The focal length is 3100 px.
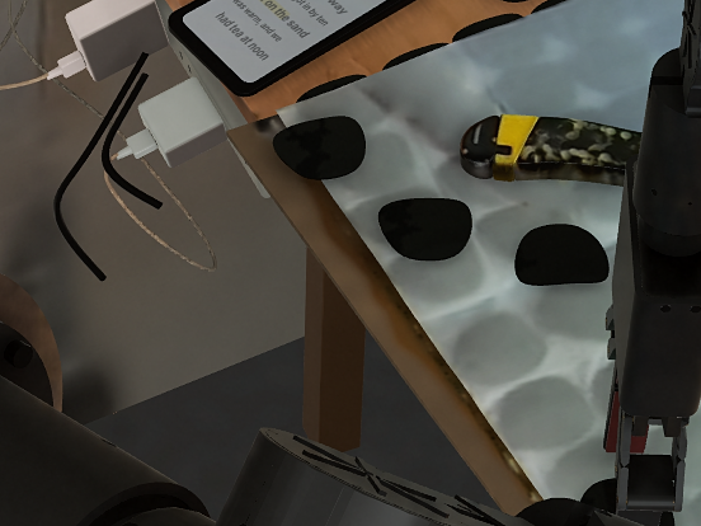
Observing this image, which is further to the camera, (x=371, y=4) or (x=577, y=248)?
(x=371, y=4)

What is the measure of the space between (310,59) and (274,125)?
0.370 ft

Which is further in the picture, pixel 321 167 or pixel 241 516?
pixel 321 167

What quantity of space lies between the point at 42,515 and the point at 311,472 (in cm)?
11.7

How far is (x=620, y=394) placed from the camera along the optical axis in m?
1.55

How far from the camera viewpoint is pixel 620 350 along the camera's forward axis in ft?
5.10

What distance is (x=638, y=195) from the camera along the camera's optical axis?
1.48 metres

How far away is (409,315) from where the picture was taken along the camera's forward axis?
5.878 feet

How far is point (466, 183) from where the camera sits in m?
1.84

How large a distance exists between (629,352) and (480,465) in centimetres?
22.6

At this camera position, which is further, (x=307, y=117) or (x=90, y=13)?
(x=90, y=13)

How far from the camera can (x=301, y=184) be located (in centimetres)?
185.3

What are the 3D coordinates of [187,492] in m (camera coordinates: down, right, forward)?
(0.084, -0.060, 1.136)

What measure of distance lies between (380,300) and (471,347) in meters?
0.07

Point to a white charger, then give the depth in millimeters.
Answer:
(172, 118), 2056 millimeters

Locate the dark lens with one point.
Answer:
(445, 222)

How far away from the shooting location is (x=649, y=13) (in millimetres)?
1939

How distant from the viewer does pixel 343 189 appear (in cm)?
184.1

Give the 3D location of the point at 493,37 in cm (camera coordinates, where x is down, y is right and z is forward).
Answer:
(-14.0, 8.9, 192.2)
